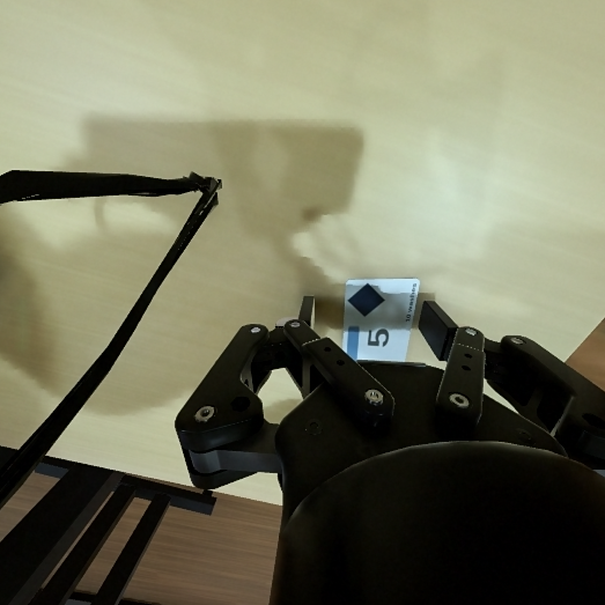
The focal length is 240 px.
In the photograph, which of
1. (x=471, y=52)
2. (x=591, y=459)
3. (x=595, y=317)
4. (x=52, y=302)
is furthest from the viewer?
(x=52, y=302)

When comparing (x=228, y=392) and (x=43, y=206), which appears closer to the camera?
(x=228, y=392)

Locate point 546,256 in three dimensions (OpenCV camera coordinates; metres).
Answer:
(0.156, -0.029, 0.136)

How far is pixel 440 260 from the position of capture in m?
0.146

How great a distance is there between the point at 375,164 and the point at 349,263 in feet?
0.189

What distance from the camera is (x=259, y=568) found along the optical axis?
139.8cm

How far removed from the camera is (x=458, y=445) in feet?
0.122

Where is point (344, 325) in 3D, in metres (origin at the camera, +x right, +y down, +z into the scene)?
(0.034, 0.017, 0.173)

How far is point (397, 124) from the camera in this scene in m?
0.121

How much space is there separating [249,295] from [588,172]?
21.2 cm

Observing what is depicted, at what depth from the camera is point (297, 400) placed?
0.213 meters

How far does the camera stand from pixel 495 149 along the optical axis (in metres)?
0.118

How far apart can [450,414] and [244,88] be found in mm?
170

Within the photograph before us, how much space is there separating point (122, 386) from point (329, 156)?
252 mm

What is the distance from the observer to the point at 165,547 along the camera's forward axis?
4.565ft

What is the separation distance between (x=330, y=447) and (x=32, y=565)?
0.532 meters

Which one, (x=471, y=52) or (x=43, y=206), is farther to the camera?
(x=43, y=206)

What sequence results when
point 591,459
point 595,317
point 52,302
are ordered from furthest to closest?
point 52,302, point 595,317, point 591,459

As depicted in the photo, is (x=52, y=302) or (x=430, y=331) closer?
(x=430, y=331)

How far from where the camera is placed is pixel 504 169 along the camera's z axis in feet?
0.398

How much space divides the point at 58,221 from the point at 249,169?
0.131 meters

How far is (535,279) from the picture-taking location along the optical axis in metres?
0.142

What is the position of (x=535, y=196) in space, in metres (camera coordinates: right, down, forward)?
(0.135, -0.061, 0.124)
